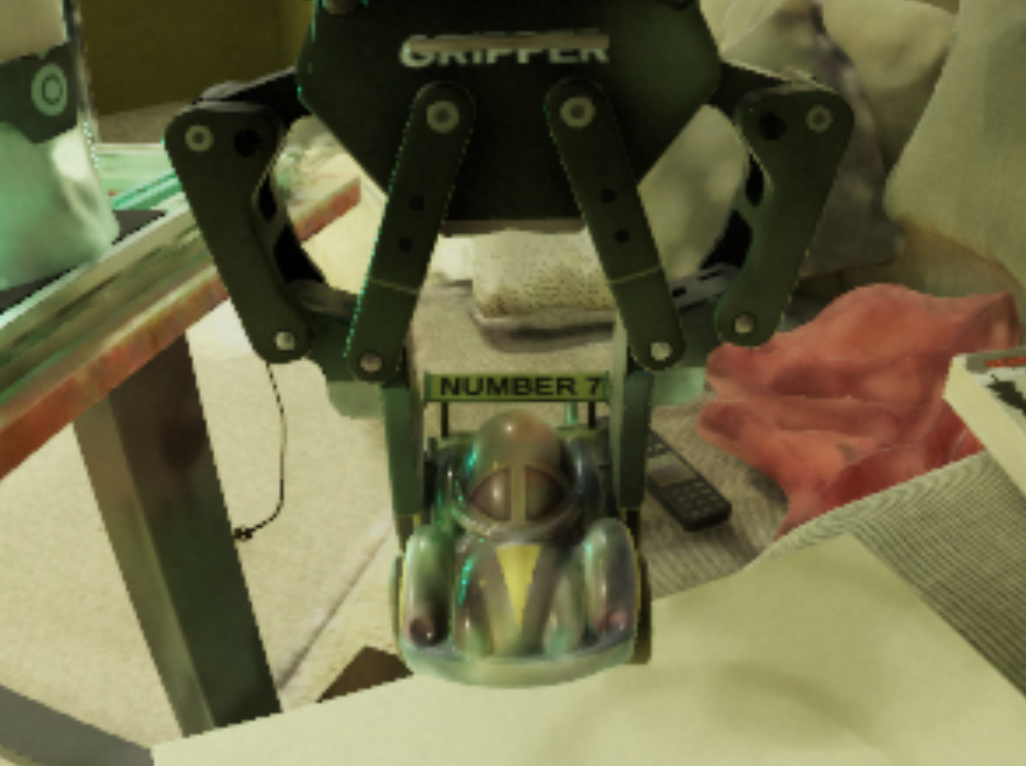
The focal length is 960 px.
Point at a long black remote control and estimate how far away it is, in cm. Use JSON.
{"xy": [698, 508], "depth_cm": 88.2}
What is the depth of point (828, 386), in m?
1.071
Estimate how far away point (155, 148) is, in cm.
83.2
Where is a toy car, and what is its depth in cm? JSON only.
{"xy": [537, 515], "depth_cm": 21.7}
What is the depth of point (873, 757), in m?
0.259
